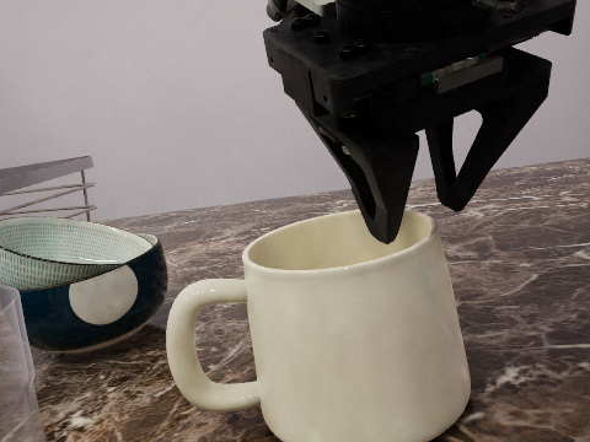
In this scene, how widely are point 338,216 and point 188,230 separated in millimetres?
443

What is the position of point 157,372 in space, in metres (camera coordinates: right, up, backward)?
(-0.084, -0.094, -0.335)

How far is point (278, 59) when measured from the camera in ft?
0.675

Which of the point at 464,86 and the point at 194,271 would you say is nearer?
the point at 464,86

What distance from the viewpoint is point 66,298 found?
33.8 cm

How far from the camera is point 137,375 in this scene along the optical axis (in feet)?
1.105

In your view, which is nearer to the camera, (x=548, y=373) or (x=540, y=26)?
(x=540, y=26)

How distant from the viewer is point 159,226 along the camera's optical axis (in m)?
0.757

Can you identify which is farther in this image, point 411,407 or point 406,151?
point 411,407

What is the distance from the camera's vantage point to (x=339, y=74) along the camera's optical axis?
170 millimetres

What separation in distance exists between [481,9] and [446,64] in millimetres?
22

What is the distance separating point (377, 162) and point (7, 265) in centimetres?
26.0

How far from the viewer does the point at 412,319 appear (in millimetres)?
213

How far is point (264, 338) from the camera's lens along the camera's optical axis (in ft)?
0.756

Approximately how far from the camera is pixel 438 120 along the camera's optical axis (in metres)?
0.190

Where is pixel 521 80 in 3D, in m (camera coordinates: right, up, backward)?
(0.083, 0.052, -0.197)

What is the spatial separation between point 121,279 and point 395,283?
20.8cm
